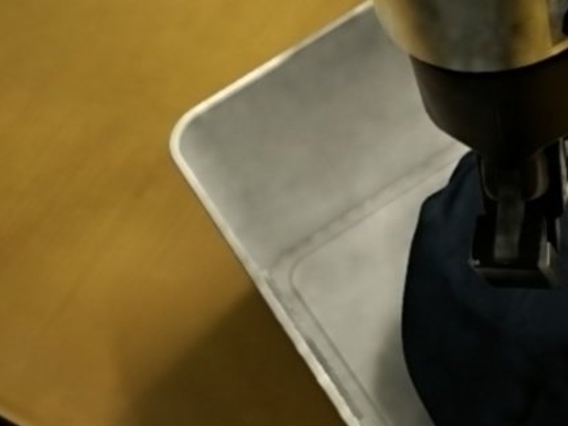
1. How far apart are point x=49, y=310 and point x=352, y=230 in real space, point to point in mm?
225
2. What's the depth to point x=203, y=107 in mm?
629
3. Please tell me the depth of point x=387, y=283 as seen from the camera. (in mm)
715
4. Depth comparison between point x=49, y=310 and point x=363, y=6: which is farther?
point x=49, y=310
5. the camera and point x=334, y=137 less than 340 mm apart?
No
6. Camera distance of point x=352, y=230 in mm?
745
7. What is the Euclidean distance between point x=203, y=107 and point x=387, y=283 in mm?
178
8. What's the range from the camera to point x=417, y=402 in mm?
664
